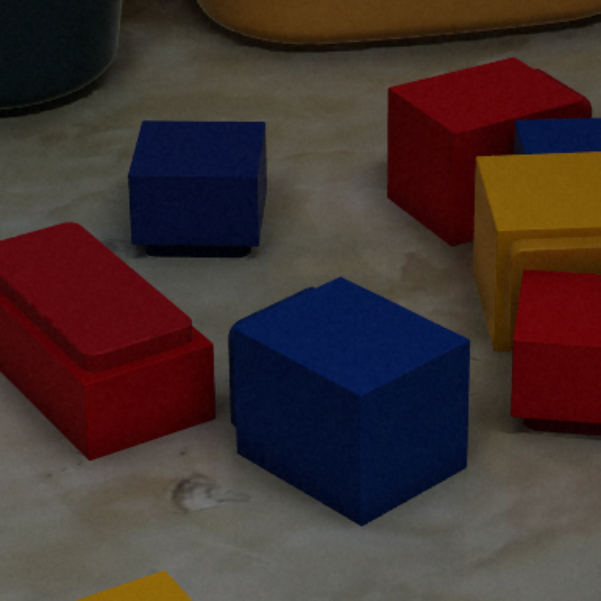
The camera is separated from the small blue toy brick @ (x=203, y=213) by 576mm.
Looking through the camera, the spot at (x=498, y=178) is about 550mm away.
The spot at (x=16, y=327) sits 521mm from the camera.
Looking at the spot at (x=64, y=244) and the spot at (x=298, y=100), the camera sits closer to the spot at (x=64, y=244).
Seen from the camera, the spot at (x=58, y=392) lies at a depth of 510mm.
The image puts the spot at (x=47, y=545) at a depth of 478mm.
The camera sees the spot at (x=462, y=85) at a depth of 598mm.
